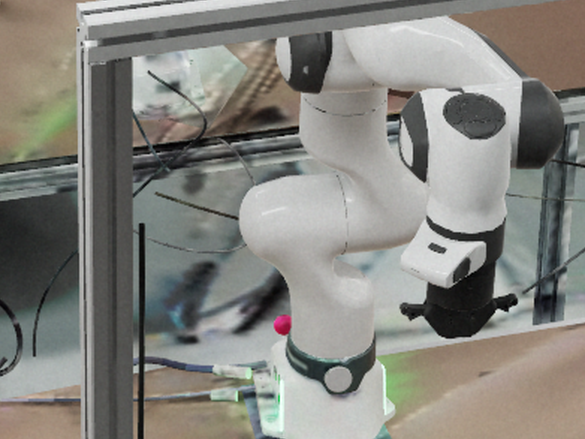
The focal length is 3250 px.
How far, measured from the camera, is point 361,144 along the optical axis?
4.121m

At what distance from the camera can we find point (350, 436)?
14.322 ft

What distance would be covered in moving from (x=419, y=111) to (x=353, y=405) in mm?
850

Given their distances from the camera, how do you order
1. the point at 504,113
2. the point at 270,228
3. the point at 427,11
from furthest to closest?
the point at 270,228 → the point at 504,113 → the point at 427,11

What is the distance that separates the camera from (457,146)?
3.499 meters

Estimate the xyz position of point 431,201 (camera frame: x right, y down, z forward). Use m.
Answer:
(0.153, -0.020, 3.568)

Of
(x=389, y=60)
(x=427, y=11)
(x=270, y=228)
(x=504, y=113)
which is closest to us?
(x=427, y=11)

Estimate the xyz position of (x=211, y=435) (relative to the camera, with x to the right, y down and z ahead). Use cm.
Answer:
(-10.9, 29.1, 439.6)

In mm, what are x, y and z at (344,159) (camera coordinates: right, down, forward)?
(66, -76, 4130)

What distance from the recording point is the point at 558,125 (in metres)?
3.615

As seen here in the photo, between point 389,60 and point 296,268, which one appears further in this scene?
point 296,268

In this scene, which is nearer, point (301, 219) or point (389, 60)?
point (389, 60)

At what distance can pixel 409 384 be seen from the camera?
4.508 metres

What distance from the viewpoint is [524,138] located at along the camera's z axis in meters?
3.598

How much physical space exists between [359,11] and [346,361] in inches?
57.58

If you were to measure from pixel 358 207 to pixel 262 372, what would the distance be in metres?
0.406

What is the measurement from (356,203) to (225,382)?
16.99 inches

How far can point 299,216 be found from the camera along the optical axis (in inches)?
164.63

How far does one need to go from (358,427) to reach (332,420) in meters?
0.040

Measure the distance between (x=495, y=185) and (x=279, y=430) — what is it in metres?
0.950

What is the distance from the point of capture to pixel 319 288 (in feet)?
13.909

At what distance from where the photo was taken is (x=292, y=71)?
3.947 m

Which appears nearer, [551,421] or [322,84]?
[322,84]
